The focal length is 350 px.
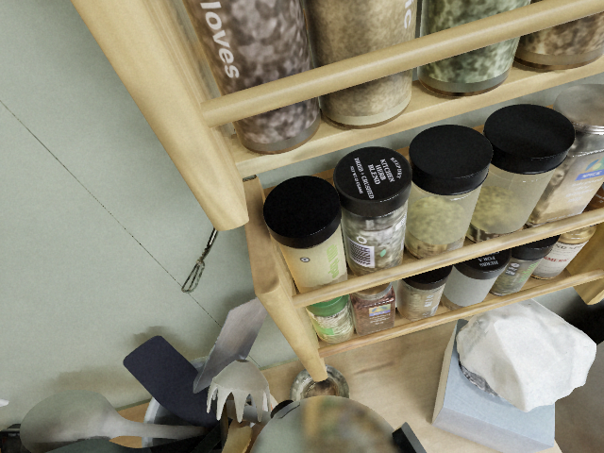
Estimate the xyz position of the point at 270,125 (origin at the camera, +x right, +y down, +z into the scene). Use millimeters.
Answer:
(-14, -44, 155)

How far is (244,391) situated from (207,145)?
8.93 inches

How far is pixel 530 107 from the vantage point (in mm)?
230

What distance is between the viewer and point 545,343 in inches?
14.21

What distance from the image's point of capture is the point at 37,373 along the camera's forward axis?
447 mm

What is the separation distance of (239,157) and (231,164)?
1.6cm

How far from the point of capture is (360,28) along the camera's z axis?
0.131 metres

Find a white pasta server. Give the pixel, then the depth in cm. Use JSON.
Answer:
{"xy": [229, 379], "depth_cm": 29.6}

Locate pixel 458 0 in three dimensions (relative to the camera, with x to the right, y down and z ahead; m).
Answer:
(0.061, -0.089, 0.139)

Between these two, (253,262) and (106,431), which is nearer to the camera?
(253,262)

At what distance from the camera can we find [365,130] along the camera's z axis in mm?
175

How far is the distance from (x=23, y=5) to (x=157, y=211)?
148 mm

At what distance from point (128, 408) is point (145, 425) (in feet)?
0.807

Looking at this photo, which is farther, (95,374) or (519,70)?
(95,374)

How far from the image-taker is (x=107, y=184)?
0.249 meters

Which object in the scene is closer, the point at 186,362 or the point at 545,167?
the point at 545,167

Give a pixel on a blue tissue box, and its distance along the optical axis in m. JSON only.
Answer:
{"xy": [514, 401], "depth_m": 0.360}

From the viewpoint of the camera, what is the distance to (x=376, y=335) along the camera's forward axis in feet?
1.161

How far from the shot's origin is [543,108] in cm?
22.8
